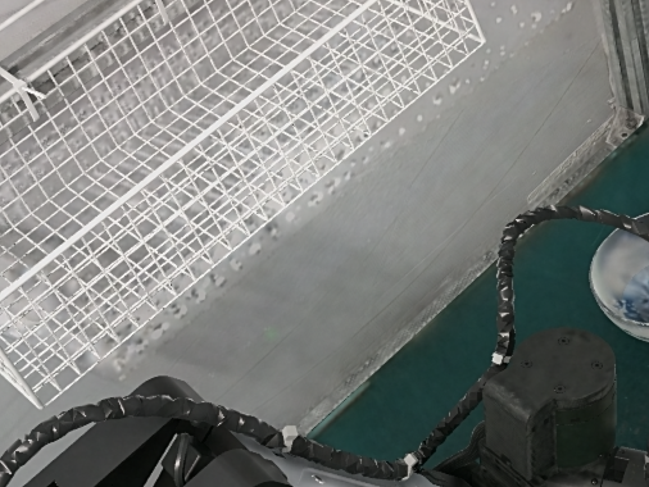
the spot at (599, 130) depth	1.42 meters
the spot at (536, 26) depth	1.30 meters
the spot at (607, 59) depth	1.38 meters
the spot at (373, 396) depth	1.25 meters
